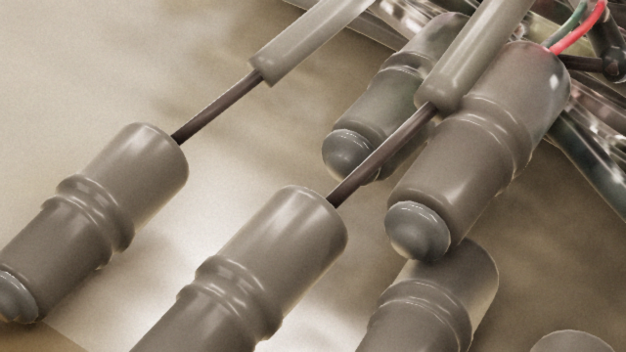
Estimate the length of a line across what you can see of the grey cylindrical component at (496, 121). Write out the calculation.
True size ≈ 2.1 cm
Endpoints: (465, 94), (531, 151)
Apparent size = √((531 - 465)² + (151 - 94)²) = 87 px
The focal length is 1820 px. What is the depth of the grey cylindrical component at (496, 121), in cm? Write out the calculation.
Distance = focal length · true size / apparent size = 1820 · 2.1 / 87 = 43.9 cm
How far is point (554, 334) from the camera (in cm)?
39.5
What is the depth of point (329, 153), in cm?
45.4
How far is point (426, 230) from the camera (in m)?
0.411
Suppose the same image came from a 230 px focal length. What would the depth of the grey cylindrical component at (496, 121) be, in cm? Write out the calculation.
Distance = focal length · true size / apparent size = 230 · 2.1 / 87 = 5.6 cm
